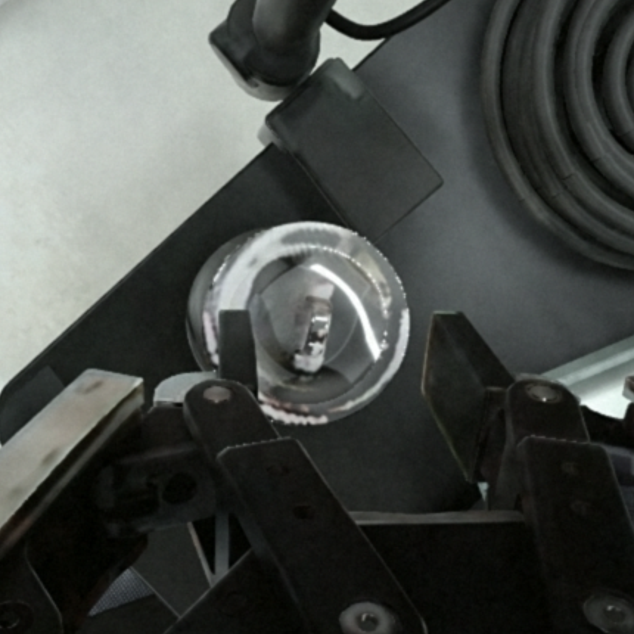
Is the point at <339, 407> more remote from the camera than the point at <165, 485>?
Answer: yes
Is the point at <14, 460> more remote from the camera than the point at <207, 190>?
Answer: no
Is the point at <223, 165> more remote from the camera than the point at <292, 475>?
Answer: yes
